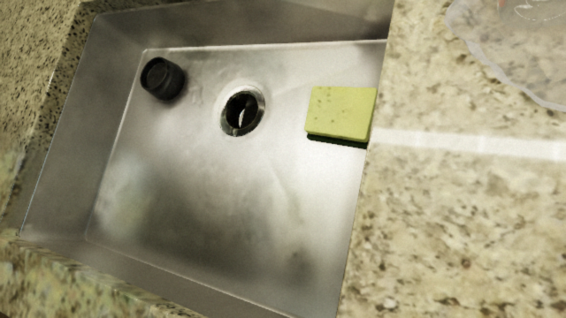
Operator: Find the depth of the black stopper at x=152, y=75. Answer in meters.
Robot: About 0.600 m
Operator: Let me know the depth of the point at x=311, y=195. Answer in meters.
Robot: About 0.450 m
Operator: The point at x=522, y=314 is how far from the camera in meters?
Robot: About 0.219 m
Operator: Quick one: the point at x=102, y=116 or the point at x=564, y=168, which is farther out from the camera?
Robot: The point at x=102, y=116
Operator: what is distance of the point at x=14, y=71 to the camera
Answer in meters.
Robot: About 0.590 m
